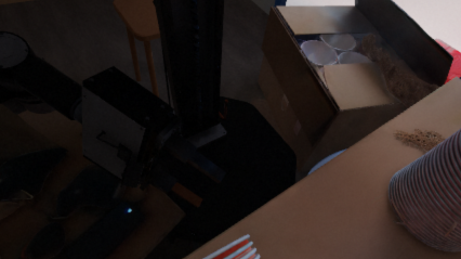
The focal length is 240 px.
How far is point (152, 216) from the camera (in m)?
0.573
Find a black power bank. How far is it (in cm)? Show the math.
Location: (114, 223)
Endpoints: (103, 217), (127, 241)
Size in pixels = √((127 − 103)² + (241 − 217)²) = 34 px
True size ≈ 7.4 cm
Distance from the camera = focal length × true size / size in pixels = 240 × 7.4 / 34 = 52.2 cm
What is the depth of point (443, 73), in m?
0.852
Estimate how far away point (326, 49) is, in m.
1.070
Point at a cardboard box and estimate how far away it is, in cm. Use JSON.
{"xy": [419, 57], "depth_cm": 94.6}
